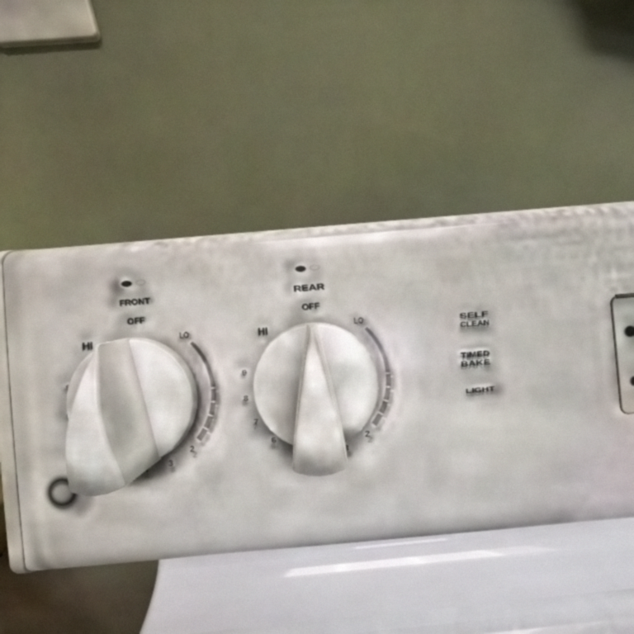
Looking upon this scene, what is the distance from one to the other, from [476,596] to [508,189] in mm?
300

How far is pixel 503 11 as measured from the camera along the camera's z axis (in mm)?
169

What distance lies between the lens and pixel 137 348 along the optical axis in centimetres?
9.5

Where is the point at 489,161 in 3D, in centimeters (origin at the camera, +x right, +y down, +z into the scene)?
(14.0, -12.6, 20.0)

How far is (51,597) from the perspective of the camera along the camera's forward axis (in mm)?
364

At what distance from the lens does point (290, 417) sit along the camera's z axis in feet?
0.31

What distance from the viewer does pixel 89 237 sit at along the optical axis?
0.670ft

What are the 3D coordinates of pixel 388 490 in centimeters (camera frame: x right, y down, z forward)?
(3.0, 7.2, 10.2)

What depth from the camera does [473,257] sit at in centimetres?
10.3

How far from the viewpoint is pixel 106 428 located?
7.8cm

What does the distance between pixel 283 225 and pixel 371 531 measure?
20.4cm

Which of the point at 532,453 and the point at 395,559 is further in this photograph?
the point at 395,559

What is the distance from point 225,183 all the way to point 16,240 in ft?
0.59

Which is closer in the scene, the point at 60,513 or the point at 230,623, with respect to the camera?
the point at 60,513

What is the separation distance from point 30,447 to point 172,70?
236 millimetres

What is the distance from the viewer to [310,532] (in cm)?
10.2

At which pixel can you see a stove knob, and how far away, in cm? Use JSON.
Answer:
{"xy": [152, 397], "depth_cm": 9.5}
